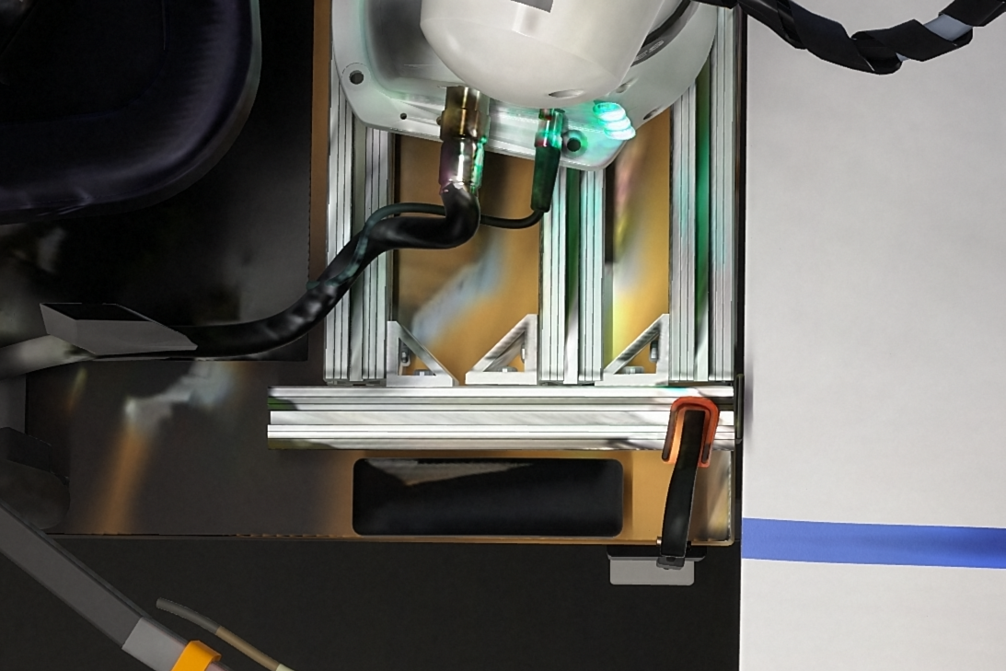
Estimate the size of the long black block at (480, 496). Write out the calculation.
Actual span ≈ 15.6 cm
Opposite edges: (352, 496), (623, 498)
Span in the image = √((623 - 352)² + (498 - 496)²) = 271 px
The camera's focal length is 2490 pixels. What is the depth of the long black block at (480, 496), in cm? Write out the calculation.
Distance from the camera = focal length × actual span / span in the image = 2490 × 15.6 / 271 = 143.3 cm
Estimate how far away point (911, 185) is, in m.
1.475
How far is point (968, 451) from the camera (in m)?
1.460
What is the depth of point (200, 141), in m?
1.276
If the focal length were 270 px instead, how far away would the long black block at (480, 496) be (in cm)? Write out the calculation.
Distance from the camera = focal length × actual span / span in the image = 270 × 15.6 / 271 = 15.5 cm
